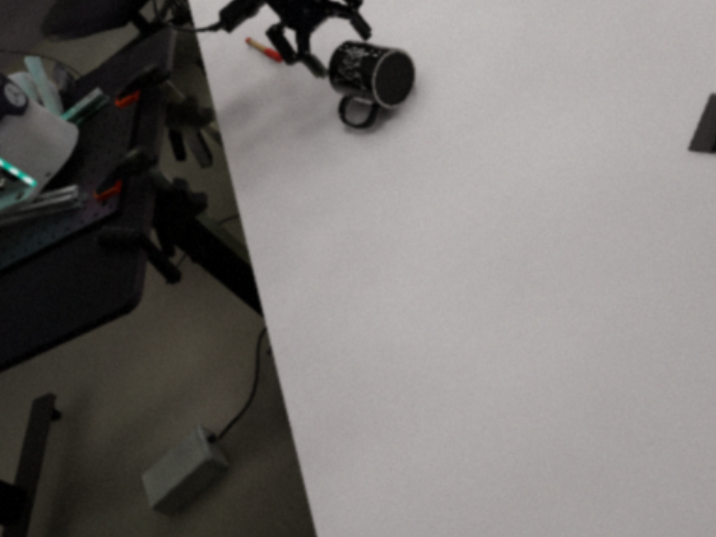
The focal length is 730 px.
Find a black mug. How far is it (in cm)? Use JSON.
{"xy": [386, 87], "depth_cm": 99.5}
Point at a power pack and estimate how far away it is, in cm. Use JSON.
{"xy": [199, 461], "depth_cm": 166.6}
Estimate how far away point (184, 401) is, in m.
1.91
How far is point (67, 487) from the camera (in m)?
1.92
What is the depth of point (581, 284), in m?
0.71
